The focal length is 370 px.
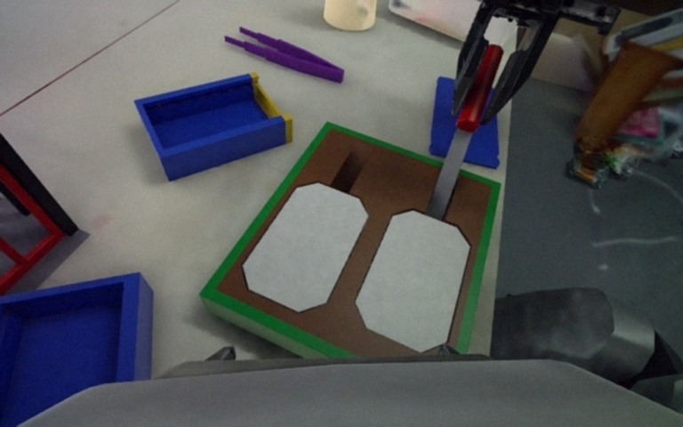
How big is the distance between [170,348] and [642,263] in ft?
5.192

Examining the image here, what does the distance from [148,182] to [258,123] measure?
90mm

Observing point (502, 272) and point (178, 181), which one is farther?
point (502, 272)

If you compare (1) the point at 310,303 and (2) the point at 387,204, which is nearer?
(1) the point at 310,303

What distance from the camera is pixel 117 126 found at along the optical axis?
29.5cm

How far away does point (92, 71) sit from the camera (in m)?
0.335

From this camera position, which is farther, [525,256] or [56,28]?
[525,256]

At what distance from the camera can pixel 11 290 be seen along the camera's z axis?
205mm

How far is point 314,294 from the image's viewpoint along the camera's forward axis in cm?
20.0

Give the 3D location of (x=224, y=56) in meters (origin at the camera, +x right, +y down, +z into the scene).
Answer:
(-0.118, -0.159, 0.371)

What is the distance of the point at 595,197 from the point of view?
4.799ft

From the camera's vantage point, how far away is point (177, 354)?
0.641 feet

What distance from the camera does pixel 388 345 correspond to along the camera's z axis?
18.7 cm

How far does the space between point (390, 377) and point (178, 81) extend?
0.374 m

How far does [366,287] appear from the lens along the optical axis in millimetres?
206

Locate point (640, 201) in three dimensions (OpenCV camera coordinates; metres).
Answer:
(1.204, -0.048, 1.473)

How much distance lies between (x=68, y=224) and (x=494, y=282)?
27.1cm

